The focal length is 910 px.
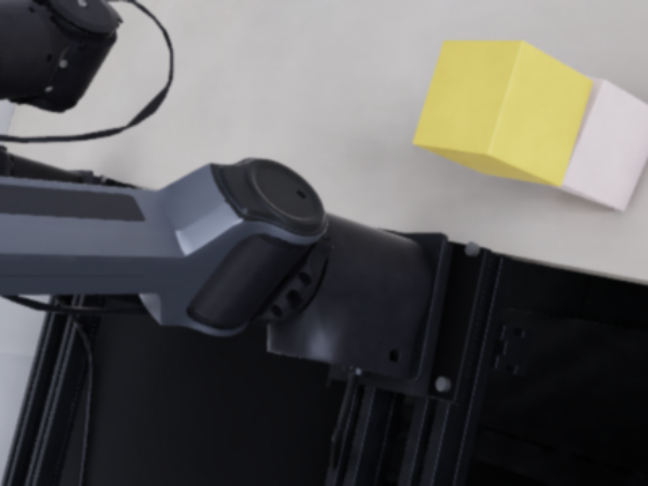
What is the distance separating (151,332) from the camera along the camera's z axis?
947 mm

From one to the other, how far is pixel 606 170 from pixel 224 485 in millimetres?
444

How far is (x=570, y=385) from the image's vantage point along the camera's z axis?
118.6 centimetres

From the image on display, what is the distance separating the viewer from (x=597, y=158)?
1.623ft

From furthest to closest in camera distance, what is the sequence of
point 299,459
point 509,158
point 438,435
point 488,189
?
point 299,459
point 488,189
point 438,435
point 509,158

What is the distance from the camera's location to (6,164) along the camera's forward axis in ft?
3.312

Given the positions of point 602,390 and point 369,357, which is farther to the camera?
point 602,390

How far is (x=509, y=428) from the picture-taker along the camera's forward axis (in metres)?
1.247

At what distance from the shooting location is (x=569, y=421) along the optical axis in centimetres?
117.4

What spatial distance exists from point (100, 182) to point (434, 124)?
25.22 inches

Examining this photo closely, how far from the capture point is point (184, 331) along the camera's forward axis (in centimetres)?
89.5

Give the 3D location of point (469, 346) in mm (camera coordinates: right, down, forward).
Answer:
(89, 64, 557)

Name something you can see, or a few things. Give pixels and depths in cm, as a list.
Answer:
- yellow cube [516,87]: 45.2 cm
- pale pinkish-white cube [596,162]: 49.5 cm

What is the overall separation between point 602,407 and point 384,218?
1.934 ft

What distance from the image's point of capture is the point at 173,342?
907mm

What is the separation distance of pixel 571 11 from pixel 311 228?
24.0cm

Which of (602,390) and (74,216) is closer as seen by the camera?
(74,216)

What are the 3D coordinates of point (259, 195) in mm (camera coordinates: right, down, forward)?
(-34, -26, 489)
